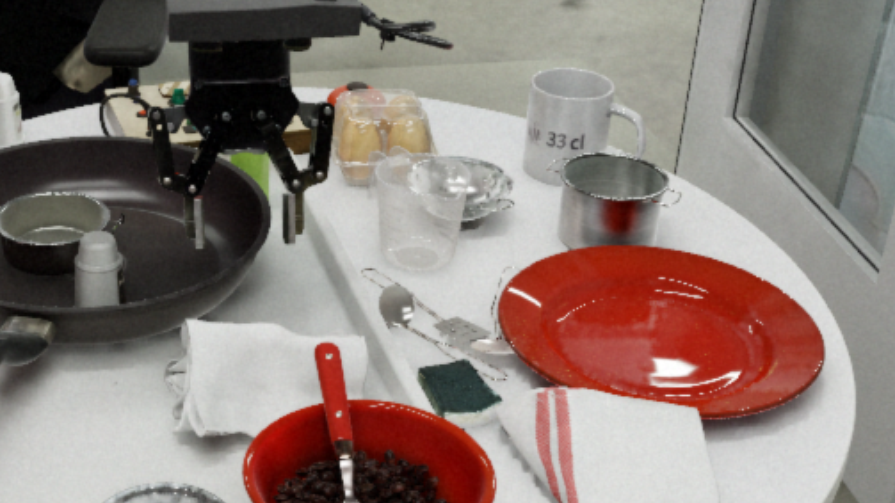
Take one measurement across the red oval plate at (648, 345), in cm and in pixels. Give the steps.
Actual size: about 25.8 cm
Edges: (502, 292), (823, 364)
Size in pixels = sqrt((823 - 502)^2 + (364 - 292)^2) = 329 px
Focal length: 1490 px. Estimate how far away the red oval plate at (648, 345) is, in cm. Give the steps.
Depth = focal length * actual size / size in pixels = 1490 * 25.8 / 329 = 116.8 cm
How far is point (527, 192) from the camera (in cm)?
145.8
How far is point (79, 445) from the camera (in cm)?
107.2
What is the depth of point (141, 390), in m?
1.14
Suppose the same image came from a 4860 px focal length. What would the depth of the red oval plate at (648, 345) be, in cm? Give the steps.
Depth = focal length * actual size / size in pixels = 4860 * 25.8 / 329 = 381.1 cm
